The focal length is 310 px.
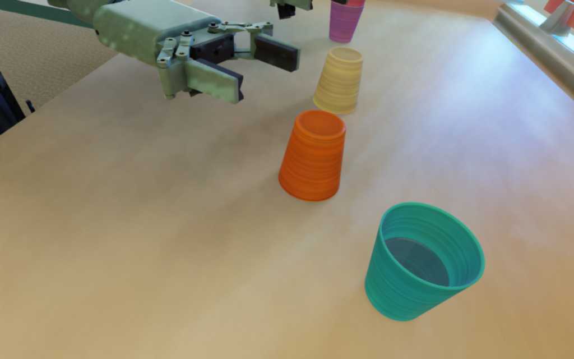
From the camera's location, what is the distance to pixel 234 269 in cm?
28.9

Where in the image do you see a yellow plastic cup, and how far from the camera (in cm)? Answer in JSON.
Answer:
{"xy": [336, 99], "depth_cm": 49.3}

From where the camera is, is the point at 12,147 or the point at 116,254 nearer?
the point at 116,254

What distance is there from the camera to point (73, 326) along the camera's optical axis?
0.788 ft

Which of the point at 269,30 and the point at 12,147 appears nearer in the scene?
the point at 269,30

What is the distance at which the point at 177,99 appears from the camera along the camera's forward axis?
1.605 ft

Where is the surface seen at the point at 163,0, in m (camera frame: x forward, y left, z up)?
(0.353, 0.140, 0.204)

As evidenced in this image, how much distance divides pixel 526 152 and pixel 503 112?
124 mm

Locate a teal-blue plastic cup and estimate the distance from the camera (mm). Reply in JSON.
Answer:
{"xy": [421, 256], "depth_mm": 270}

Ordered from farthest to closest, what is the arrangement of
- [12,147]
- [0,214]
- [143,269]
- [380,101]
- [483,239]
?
[380,101] → [12,147] → [483,239] → [0,214] → [143,269]

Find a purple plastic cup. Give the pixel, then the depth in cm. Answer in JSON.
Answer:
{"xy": [347, 17], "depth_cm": 69.6}

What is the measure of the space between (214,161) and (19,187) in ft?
0.68

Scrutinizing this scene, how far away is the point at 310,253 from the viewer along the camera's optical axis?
31.1cm

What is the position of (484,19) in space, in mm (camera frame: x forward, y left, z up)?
(1049, -666, 539)

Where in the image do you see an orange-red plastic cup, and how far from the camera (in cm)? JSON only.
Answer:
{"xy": [323, 163], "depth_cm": 32.9}

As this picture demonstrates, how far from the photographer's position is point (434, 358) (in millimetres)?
252

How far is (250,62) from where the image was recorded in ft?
2.02

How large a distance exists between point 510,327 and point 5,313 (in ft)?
1.38

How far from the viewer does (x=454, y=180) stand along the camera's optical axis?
0.42 m

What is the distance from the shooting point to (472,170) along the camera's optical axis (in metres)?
0.44

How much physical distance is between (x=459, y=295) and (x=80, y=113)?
517mm
